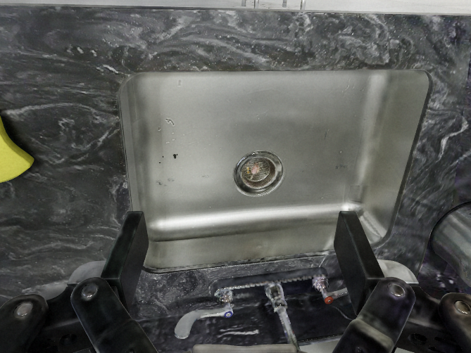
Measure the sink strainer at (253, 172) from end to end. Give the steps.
True size ≈ 10.9 cm
Endpoints: (234, 172), (281, 172)
Size in the image = 281 − 234 = 47 px
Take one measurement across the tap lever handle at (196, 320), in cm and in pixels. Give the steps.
True size ≈ 11.8 cm
Endpoints: (173, 331), (230, 304)
Size in the image = √((230 − 173)² + (331 − 304)²) = 63 px
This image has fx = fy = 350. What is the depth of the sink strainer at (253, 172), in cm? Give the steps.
Depth = focal length × true size / size in the image = 350 × 10.9 / 47 = 81.2 cm
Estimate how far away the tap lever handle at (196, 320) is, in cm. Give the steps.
Depth = focal length × true size / size in the image = 350 × 11.8 / 63 = 65.6 cm
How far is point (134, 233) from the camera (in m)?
0.141
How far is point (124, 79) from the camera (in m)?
0.506
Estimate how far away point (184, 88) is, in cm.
66.8
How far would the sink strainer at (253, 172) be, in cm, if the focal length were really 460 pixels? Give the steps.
Depth = focal length × true size / size in the image = 460 × 10.9 / 47 = 106.7 cm
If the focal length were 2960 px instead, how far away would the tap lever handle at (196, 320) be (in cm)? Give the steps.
Depth = focal length × true size / size in the image = 2960 × 11.8 / 63 = 554.4 cm
